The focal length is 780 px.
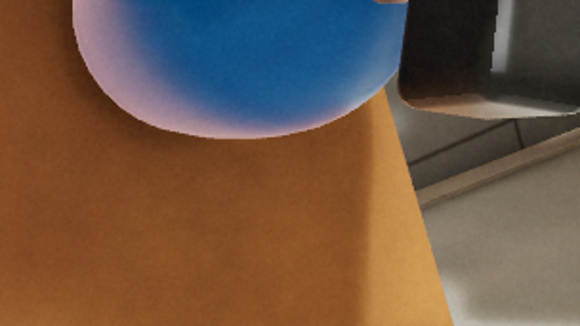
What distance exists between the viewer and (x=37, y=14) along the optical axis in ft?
0.87

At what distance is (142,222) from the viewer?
0.28 meters

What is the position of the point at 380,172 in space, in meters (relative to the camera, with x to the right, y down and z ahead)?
(0.037, 0.004, 0.316)

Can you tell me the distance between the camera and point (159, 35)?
0.594ft

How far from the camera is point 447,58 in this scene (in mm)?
109

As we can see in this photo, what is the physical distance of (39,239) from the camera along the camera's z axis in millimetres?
266

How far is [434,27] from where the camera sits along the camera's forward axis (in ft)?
0.37

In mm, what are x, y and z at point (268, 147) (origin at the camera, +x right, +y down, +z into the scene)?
(-8, -6, 297)

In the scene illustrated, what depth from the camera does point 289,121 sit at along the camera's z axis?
19.2cm

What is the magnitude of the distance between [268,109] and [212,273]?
118mm

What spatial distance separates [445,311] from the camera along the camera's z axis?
330 millimetres

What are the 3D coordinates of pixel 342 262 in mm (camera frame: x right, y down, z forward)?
(21, 40, 310)

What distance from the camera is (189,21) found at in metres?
0.17

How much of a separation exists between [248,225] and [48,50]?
0.09 m
